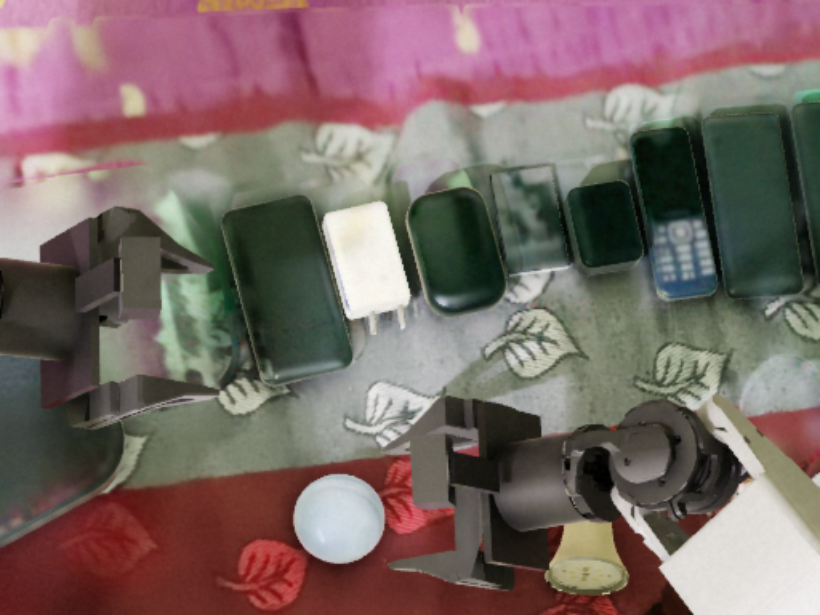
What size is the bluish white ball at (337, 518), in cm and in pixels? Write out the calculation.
Actual size ≈ 6.1 cm
Edges: (293, 518), (383, 518)
Size in the image = 383 - 293 = 90 px
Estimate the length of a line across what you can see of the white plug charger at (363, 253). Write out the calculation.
Actual size ≈ 7.5 cm
Edges: (352, 207), (379, 312)
Size in the image = √((379 - 352)² + (312 - 207)²) = 108 px
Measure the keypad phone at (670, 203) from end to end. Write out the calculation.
Actual size ≈ 12.6 cm
Edges: (656, 128), (689, 297)
Size in the image = √((689 - 656)² + (297 - 128)²) = 172 px
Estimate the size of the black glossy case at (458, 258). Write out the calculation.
Actual size ≈ 8.9 cm
Edges: (441, 190), (472, 313)
Size in the image = √((472 - 441)² + (313 - 190)²) = 127 px
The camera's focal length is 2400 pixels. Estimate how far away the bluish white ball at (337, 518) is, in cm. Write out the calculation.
Depth = focal length × actual size / size in the image = 2400 × 6.1 / 90 = 162.7 cm
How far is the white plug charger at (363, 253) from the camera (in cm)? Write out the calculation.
Depth = focal length × actual size / size in the image = 2400 × 7.5 / 108 = 166.7 cm
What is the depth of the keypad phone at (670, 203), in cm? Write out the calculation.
Depth = focal length × actual size / size in the image = 2400 × 12.6 / 172 = 175.8 cm
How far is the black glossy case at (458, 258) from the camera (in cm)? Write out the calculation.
Depth = focal length × actual size / size in the image = 2400 × 8.9 / 127 = 168.2 cm
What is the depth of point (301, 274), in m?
1.656
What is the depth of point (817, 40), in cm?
175.9
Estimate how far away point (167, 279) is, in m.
1.661
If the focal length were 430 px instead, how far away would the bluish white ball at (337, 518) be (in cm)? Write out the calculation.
Depth = focal length × actual size / size in the image = 430 × 6.1 / 90 = 29.1 cm
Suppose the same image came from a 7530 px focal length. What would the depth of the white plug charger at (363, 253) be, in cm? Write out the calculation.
Depth = focal length × actual size / size in the image = 7530 × 7.5 / 108 = 522.9 cm
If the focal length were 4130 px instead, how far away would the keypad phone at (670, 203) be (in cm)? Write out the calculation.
Depth = focal length × actual size / size in the image = 4130 × 12.6 / 172 = 302.5 cm
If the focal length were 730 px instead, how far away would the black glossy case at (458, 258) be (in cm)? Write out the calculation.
Depth = focal length × actual size / size in the image = 730 × 8.9 / 127 = 51.2 cm
